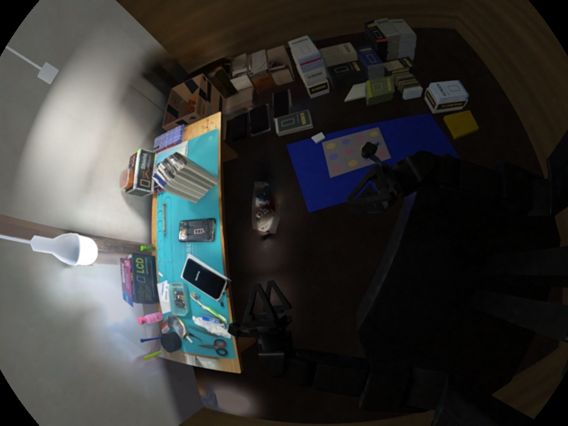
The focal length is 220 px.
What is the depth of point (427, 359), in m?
0.334
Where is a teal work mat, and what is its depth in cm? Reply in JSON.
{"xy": [175, 258], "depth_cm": 70.1}
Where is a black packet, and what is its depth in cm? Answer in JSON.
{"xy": [338, 69], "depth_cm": 85.3}
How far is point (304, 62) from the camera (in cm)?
75.0
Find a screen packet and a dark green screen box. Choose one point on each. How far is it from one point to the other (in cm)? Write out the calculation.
Screen packet: at (186, 160), depth ≈ 55.5 cm
Dark green screen box: at (285, 124), depth ≈ 93.1 cm
Offset across the image ≈ 36.9 cm
Depth offset = 93.1 - 55.5 = 37.6 cm
Straight-line distance = √(offset across the image² + depth offset²) = √(36.9² + 37.6²) = 52.7 cm
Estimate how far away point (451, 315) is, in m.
0.419
